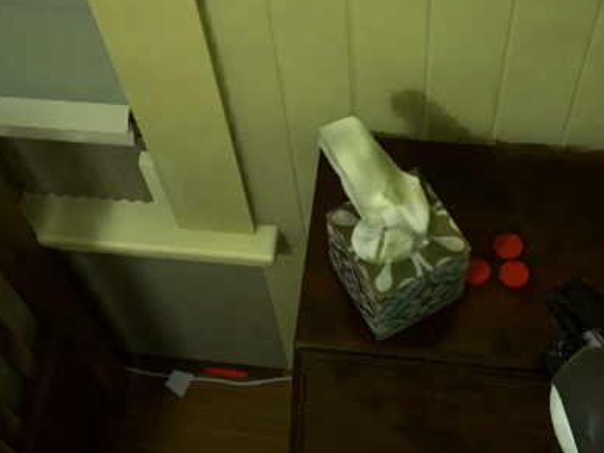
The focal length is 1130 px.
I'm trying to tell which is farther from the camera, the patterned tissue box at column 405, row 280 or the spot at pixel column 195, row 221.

The spot at pixel column 195, row 221.

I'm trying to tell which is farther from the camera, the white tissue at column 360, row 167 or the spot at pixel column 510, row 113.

The spot at pixel column 510, row 113.

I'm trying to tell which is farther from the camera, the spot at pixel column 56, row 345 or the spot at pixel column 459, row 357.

The spot at pixel column 56, row 345.

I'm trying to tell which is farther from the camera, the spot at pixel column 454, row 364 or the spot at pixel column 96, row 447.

The spot at pixel column 96, row 447.

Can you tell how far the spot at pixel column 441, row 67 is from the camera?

4.1 ft.

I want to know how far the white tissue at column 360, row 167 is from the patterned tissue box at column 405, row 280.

0.4 ft.

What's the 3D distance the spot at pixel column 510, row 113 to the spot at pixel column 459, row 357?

1.0 ft.

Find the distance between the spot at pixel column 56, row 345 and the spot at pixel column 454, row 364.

2.8 ft.

